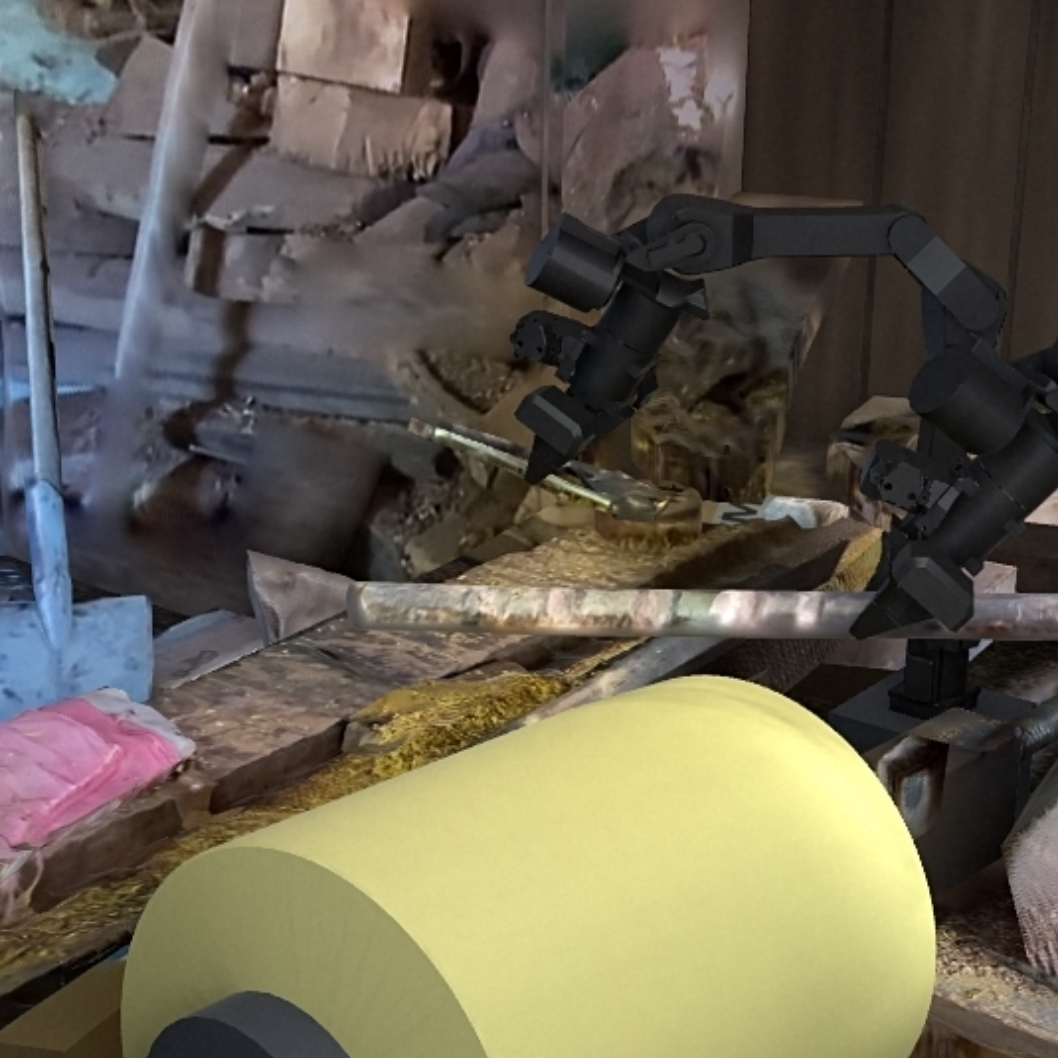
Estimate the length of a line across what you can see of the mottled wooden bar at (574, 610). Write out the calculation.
Physical size ≈ 38.2 cm
Edge pixels: (346, 606), (857, 616)
Size in pixels = √((857 - 346)² + (616 - 606)²) = 511 px
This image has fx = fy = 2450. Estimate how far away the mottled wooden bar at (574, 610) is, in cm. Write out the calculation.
Distance from the camera = focal length × physical size / size in pixels = 2450 × 38.2 / 511 = 183.2 cm
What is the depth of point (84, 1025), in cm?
165.5
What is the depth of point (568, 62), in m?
2.742
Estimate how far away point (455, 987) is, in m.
1.312
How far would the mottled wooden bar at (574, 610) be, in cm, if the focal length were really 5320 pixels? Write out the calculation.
Distance from the camera = focal length × physical size / size in pixels = 5320 × 38.2 / 511 = 397.7 cm
